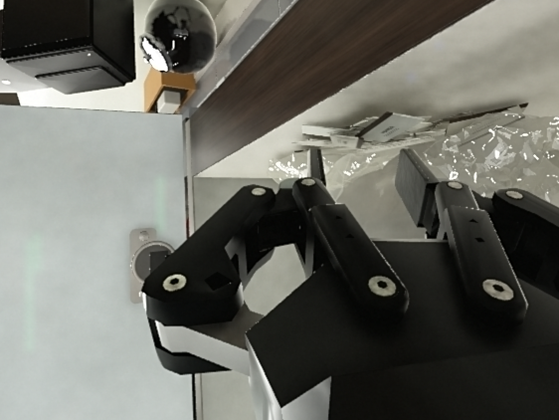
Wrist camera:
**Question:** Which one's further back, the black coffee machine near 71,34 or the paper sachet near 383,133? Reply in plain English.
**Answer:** That's the black coffee machine.

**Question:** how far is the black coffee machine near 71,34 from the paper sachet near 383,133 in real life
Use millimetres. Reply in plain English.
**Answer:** roughly 733 mm

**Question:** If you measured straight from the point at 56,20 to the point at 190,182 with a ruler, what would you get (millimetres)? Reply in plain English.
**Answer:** Looks like 606 mm.

